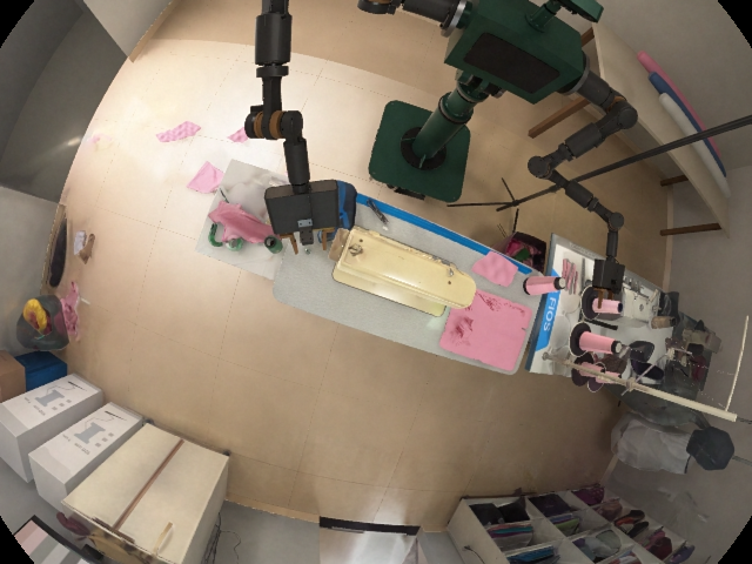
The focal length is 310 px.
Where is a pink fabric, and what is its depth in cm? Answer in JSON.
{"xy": [489, 321], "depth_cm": 99.0}
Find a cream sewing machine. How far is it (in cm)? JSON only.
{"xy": [391, 261], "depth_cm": 71.6}
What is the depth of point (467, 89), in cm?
86.8
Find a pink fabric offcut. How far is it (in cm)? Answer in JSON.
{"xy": [498, 263], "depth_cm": 99.6}
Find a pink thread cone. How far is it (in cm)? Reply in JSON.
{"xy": [585, 338], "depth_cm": 83.1}
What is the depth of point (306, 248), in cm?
88.3
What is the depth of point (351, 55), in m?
1.639
